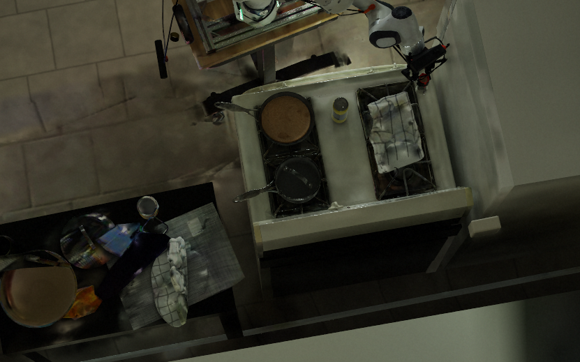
how far is the grate at x=429, y=160 from the white checked towel at x=405, y=150 in real life
roughly 0.1 metres

What is the distance between the saucepan lid at x=303, y=176 and the grey placemat at x=209, y=278, measured point to point?
About 0.6 metres apart.

In three-dimensional space, how far apart are the spot at pixel x=560, y=13 and the spot at pixel x=62, y=70?
Around 2.5 metres, point to point.

Need depth of the white checked towel at x=405, y=150 from the camera.
4.5 metres from the camera.

